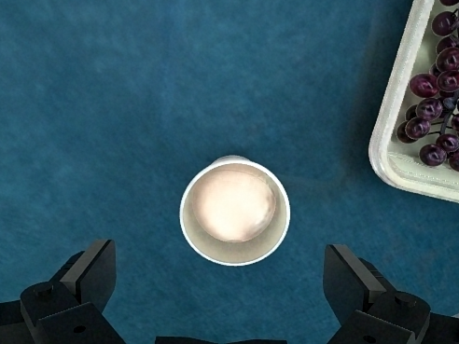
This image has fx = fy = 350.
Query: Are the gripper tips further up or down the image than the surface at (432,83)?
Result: down
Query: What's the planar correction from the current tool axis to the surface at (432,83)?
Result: right 156mm and up 78mm
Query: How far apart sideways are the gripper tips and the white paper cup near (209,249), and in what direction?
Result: left 5mm
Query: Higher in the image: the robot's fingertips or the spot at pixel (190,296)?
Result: the robot's fingertips
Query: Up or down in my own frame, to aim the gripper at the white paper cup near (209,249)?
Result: down
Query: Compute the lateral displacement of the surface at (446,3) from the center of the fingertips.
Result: right 164mm
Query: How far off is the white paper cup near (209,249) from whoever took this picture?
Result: about 250mm
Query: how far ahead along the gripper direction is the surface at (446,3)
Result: about 136mm
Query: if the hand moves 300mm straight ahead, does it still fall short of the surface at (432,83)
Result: no
